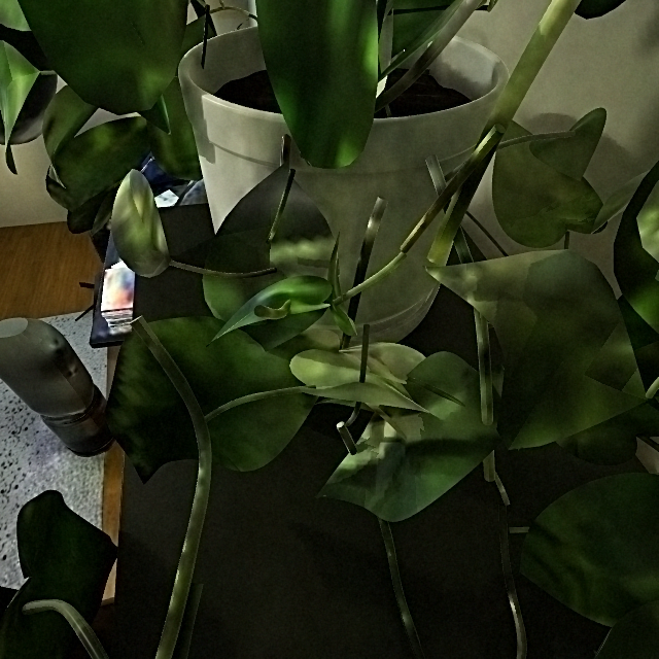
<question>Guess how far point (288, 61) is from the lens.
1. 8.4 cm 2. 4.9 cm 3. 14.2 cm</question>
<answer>3. 14.2 cm</answer>
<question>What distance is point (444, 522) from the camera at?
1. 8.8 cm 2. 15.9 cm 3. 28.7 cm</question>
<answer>3. 28.7 cm</answer>
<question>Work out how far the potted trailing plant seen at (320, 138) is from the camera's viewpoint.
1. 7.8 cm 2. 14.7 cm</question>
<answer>2. 14.7 cm</answer>
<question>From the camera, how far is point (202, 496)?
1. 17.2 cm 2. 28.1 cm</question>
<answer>1. 17.2 cm</answer>
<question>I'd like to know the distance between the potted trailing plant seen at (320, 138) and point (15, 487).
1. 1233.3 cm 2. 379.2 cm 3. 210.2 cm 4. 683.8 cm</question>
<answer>3. 210.2 cm</answer>
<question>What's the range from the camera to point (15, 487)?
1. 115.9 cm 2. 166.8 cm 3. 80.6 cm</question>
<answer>2. 166.8 cm</answer>
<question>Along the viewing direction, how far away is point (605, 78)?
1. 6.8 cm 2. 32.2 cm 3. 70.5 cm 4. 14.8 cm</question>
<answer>2. 32.2 cm</answer>
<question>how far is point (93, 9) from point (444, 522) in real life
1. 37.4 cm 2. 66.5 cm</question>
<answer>1. 37.4 cm</answer>
